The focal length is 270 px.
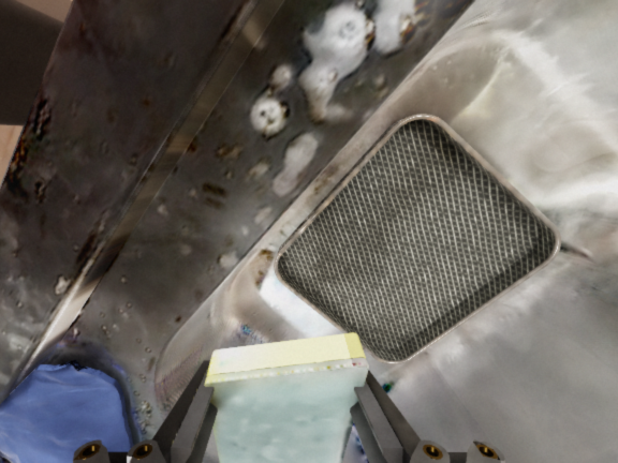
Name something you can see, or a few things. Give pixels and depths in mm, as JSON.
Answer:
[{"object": "mesh tray", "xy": [377, 262], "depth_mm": 361}]

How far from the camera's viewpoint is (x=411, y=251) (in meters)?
0.35

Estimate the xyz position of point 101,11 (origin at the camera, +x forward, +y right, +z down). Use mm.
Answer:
(113, -95, -101)

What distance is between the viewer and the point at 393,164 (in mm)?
322

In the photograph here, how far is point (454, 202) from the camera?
0.33 meters

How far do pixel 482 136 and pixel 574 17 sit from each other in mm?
109

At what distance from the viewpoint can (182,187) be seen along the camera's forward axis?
0.16m

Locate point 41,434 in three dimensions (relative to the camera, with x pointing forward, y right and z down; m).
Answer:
(0.198, -0.222, 0.168)

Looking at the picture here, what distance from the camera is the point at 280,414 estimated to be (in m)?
0.15

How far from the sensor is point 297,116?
0.14 m

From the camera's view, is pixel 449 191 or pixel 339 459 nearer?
pixel 339 459

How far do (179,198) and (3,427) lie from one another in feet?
0.82

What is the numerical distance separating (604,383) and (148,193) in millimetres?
389

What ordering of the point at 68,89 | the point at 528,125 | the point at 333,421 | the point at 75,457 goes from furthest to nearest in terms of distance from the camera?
the point at 528,125, the point at 333,421, the point at 68,89, the point at 75,457

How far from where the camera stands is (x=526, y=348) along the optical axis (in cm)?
32.2

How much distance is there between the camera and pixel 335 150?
15.0 centimetres

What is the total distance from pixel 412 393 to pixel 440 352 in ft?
0.22

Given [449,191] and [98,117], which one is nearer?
[98,117]
